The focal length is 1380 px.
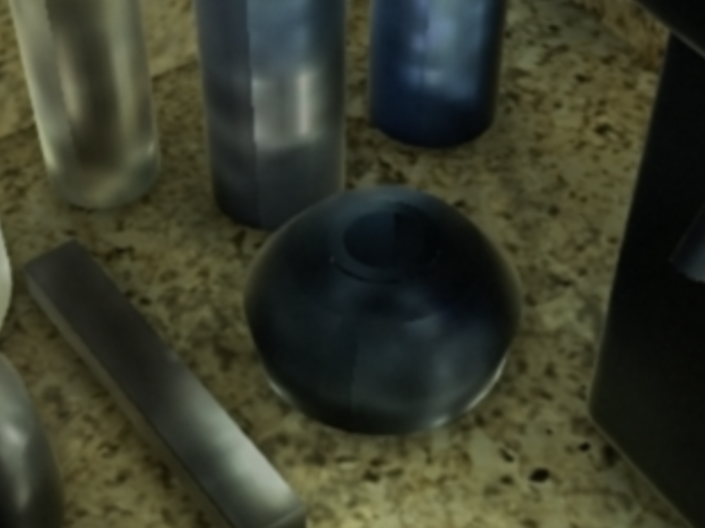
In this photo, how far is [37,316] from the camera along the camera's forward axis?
0.65 metres

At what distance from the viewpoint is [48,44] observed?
625mm

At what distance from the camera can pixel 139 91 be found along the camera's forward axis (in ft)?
2.18

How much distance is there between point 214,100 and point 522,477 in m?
0.22

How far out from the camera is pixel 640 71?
77.6 centimetres

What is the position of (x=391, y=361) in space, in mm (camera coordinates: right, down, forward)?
(16, 40, 575)

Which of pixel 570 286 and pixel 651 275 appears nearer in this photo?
pixel 651 275

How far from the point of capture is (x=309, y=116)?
641 millimetres

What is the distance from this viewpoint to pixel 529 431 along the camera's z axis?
60.9cm

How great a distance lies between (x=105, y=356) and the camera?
1.983 ft

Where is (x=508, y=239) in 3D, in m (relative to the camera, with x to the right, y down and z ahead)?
(0.076, -0.012, 0.689)

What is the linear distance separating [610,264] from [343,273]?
15.8 centimetres

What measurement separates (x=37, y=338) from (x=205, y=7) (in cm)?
17.4

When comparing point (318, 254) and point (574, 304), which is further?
point (574, 304)

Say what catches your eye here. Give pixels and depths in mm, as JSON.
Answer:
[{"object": "small dark pot", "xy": [440, 304], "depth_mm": 579}, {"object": "grey rectangular bar", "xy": [130, 359], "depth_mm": 604}]

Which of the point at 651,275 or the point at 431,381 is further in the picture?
the point at 431,381

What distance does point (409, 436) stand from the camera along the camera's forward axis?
606 millimetres

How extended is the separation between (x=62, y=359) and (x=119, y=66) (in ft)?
0.46
